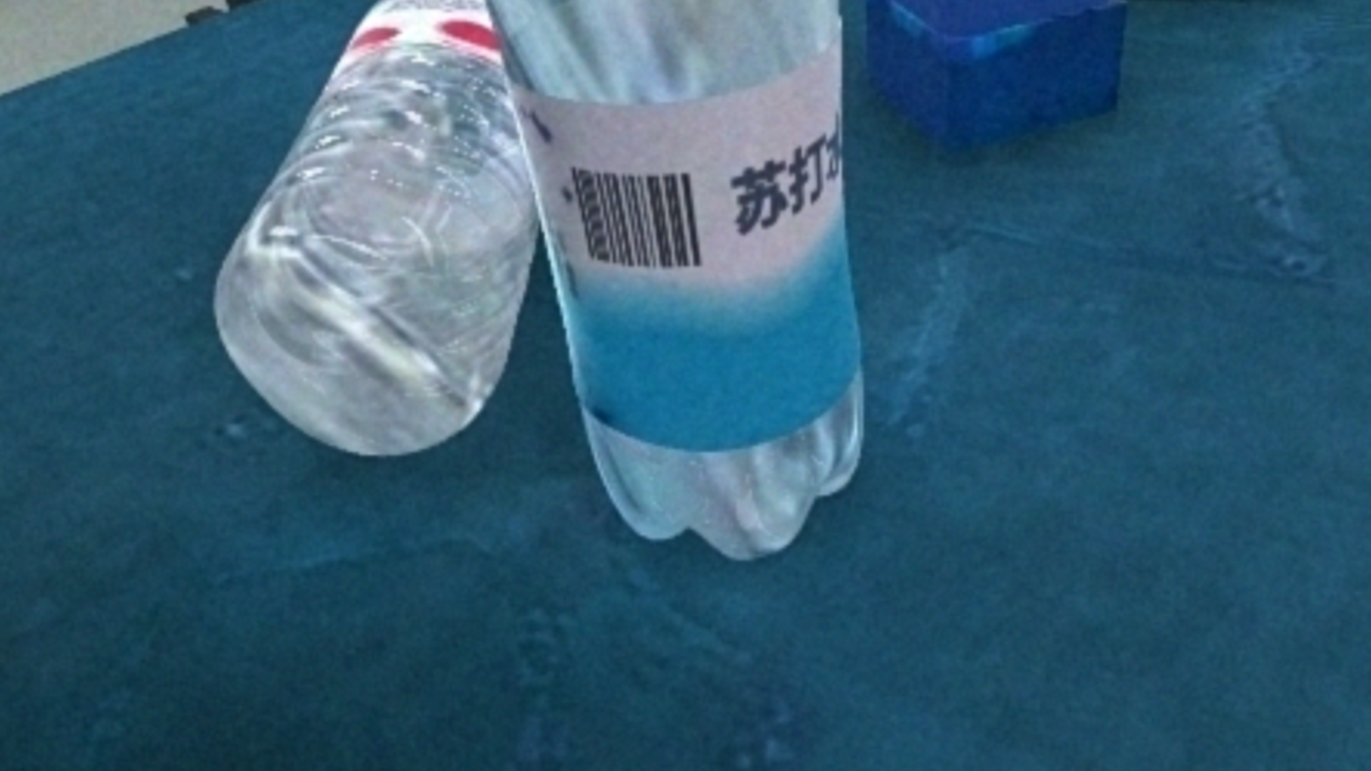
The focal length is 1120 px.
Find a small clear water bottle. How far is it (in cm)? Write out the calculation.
Pixel: (654, 209)
Endpoints: (519, 129), (841, 86)
Apparent size = √((841 − 519)² + (129 − 86)²) = 325 px
Real size ≈ 5.2 cm
Depth = focal length × real size / apparent size = 1120 × 5.2 / 325 = 17.9 cm
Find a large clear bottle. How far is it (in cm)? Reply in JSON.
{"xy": [348, 286], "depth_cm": 22.9}
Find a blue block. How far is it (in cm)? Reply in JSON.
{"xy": [1029, 1], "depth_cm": 34.1}
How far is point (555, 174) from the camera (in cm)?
18.1
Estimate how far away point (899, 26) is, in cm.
36.8
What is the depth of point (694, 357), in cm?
19.1
